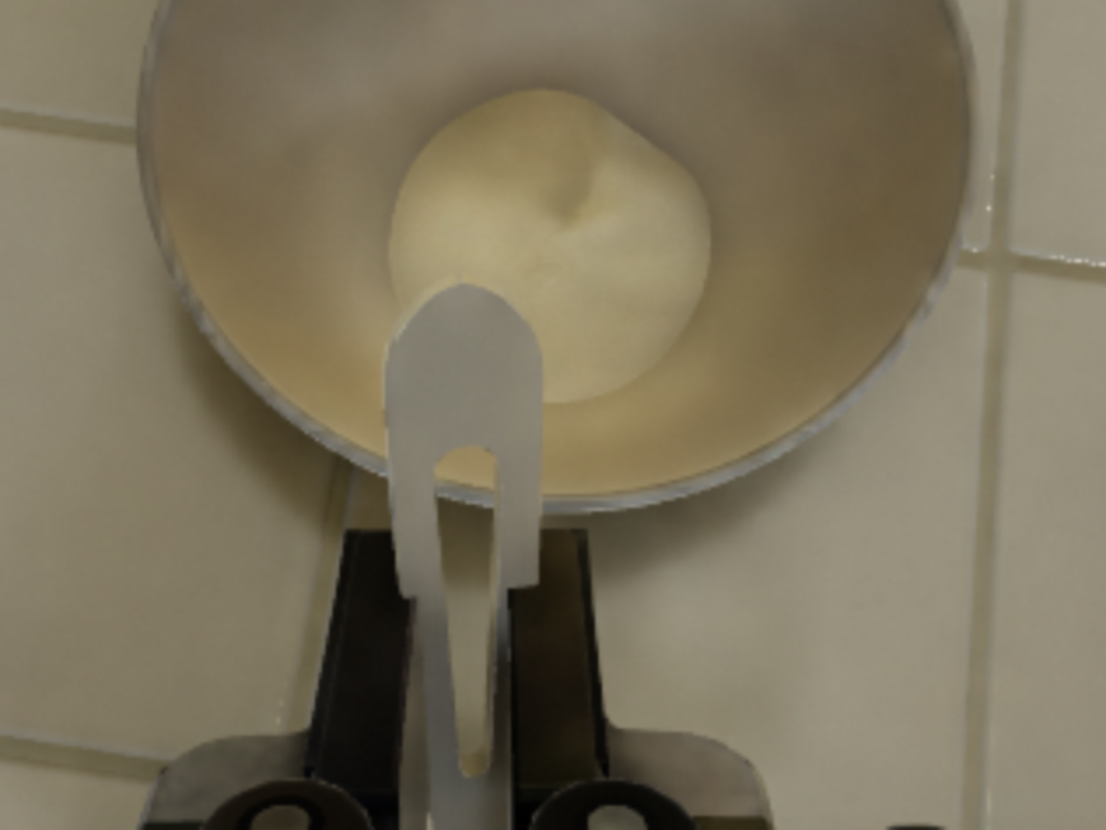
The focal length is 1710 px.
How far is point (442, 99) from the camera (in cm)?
31.2
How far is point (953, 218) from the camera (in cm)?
25.0
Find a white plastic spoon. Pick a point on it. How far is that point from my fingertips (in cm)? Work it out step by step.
Where the fingertips would meet: pixel (472, 620), depth ~ 16.0 cm
White plastic spoon: pixel (449, 372), depth ~ 13.5 cm
Forward = object depth - fingertip depth = 13.5 - 16.0 = -2.5 cm
Right of the fingertips ~ -0.1 cm
Down from the fingertips ~ -2.4 cm
Straight-line distance = sqrt(forward**2 + right**2 + down**2) = sqrt((-2.5)**2 + (-0.1)**2 + (-2.4)**2) = 3.5 cm
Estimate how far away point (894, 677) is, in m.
0.288
